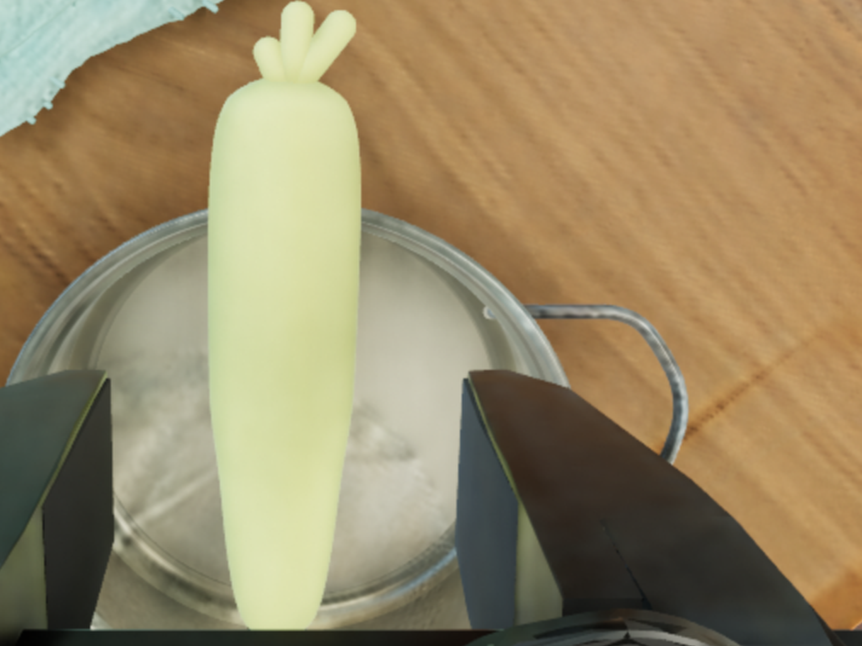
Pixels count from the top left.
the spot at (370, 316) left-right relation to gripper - right
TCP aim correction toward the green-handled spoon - left by 0.5 centimetres, up by 0.5 centimetres
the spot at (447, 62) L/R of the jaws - right
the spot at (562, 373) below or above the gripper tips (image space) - above
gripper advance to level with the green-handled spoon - 2.5 centimetres
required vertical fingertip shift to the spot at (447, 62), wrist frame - up by 4.4 centimetres
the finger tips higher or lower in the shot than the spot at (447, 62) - lower
